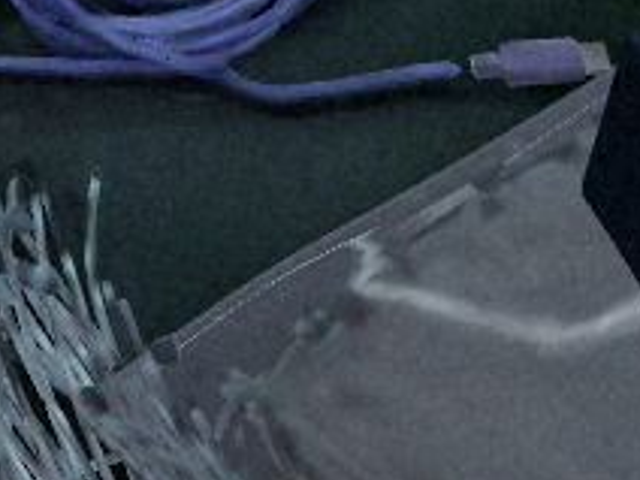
- Give me the depth of the coiled purple cable at (92, 25).
A) 18.8 centimetres
B) 13.3 centimetres
C) 26.4 centimetres
D) 9.5 centimetres
- B) 13.3 centimetres
- Checking: how far is the coiled purple cable at (92, 25) from the spot at pixel (4, 327)?
A) 0.7 centimetres
B) 3.2 centimetres
C) 1.5 centimetres
D) 6.7 centimetres
- D) 6.7 centimetres
- Checking: how far is the spot at pixel (58, 424) from the spot at pixel (40, 309)?
- 2.5 centimetres
- Looking from the camera, how much further away is the spot at pixel (58, 424) than the spot at pixel (602, 185)?
A) 4.2 centimetres
B) 6.4 centimetres
- A) 4.2 centimetres
- Give me the depth of the spot at pixel (119, 336).
A) 13.0 centimetres
B) 20.4 centimetres
- A) 13.0 centimetres
- How far into the scene is the spot at pixel (40, 309), counting from the camera?
A) 7.5 centimetres
B) 2.5 centimetres
C) 4.3 centimetres
D) 13.1 centimetres
- D) 13.1 centimetres
- From where this photo was taken, how far away is the spot at pixel (200, 70)?
A) 13.7 centimetres
B) 7.3 centimetres
C) 25.8 centimetres
- A) 13.7 centimetres
